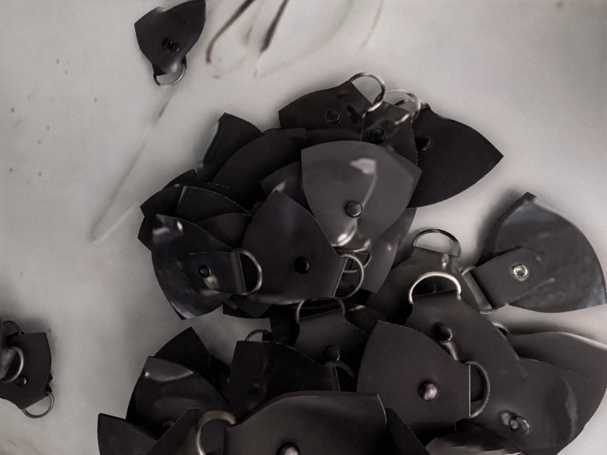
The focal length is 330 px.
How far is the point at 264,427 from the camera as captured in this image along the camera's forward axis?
107 mm

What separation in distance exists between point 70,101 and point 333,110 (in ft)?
0.693

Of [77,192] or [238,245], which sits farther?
[77,192]

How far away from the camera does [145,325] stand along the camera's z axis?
0.227 m

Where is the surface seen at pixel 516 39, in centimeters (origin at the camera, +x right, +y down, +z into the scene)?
(11.1, -9.8, 17.1)

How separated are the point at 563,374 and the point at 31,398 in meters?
0.331

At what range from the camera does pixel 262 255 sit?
6.41 inches

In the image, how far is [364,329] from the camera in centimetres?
16.5

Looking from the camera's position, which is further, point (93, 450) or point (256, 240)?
point (93, 450)

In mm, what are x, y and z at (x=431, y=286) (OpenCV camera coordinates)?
(66, 30, 167)

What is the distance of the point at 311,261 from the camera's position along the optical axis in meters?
0.156

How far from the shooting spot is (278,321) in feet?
0.572

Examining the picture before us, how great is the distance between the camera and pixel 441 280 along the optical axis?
169 mm

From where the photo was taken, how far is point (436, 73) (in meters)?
0.181

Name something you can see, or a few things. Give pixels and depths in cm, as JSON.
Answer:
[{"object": "black leather fob", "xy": [322, 107], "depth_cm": 18.5}]

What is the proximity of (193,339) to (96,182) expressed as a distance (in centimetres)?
14.2

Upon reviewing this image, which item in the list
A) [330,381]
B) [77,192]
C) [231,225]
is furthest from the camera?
[77,192]

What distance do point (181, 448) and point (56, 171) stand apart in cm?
24.4
